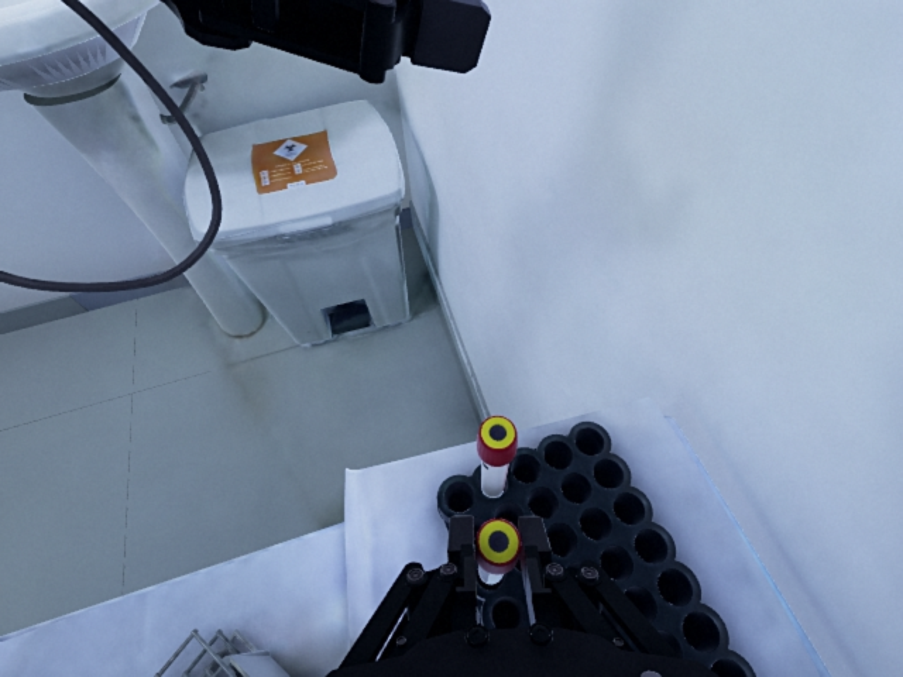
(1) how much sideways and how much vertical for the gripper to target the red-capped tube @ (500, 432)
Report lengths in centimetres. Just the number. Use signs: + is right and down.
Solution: 0.2, -2.8
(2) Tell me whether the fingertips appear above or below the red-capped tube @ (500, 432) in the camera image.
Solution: below
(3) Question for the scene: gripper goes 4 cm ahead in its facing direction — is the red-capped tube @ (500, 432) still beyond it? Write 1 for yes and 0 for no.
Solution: 0
